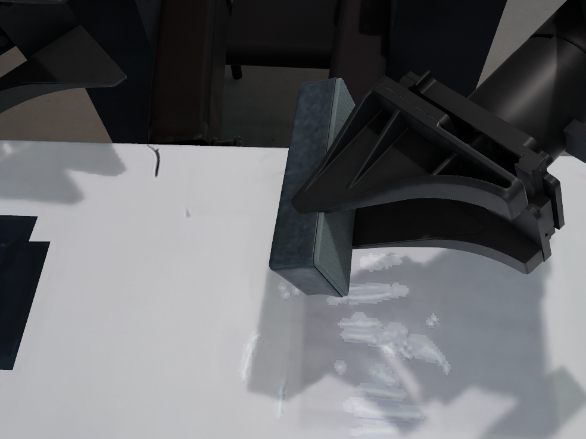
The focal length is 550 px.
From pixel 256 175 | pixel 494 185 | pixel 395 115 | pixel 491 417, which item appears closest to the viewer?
pixel 494 185

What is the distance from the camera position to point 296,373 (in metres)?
0.380

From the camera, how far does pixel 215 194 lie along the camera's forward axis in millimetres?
457

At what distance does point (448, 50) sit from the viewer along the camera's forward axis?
794 millimetres

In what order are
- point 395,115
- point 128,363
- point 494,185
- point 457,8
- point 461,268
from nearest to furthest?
point 494,185 < point 395,115 < point 128,363 < point 461,268 < point 457,8

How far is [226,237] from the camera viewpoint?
43.6 centimetres

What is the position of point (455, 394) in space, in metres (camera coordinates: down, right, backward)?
(0.117, 0.109, -0.370)

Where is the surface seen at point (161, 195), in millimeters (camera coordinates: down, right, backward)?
(-20, -109, -459)

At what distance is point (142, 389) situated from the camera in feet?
1.242

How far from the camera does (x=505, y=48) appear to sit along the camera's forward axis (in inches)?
62.26

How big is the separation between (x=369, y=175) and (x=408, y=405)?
0.556 ft

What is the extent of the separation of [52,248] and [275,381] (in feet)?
0.678

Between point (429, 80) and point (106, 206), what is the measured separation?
0.938ft

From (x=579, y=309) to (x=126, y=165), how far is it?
37.5 centimetres

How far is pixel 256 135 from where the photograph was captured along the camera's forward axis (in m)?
1.453

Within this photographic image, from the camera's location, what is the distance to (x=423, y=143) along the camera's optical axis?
0.283m

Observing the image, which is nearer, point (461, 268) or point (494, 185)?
point (494, 185)

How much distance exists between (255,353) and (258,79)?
126.6 centimetres

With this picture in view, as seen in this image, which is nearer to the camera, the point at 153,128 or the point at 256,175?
the point at 256,175

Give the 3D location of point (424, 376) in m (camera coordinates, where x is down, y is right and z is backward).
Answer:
(0.107, 0.090, -0.376)

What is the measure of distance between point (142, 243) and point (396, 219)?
0.209 metres

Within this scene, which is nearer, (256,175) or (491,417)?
(491,417)

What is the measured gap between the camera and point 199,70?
80.5 centimetres
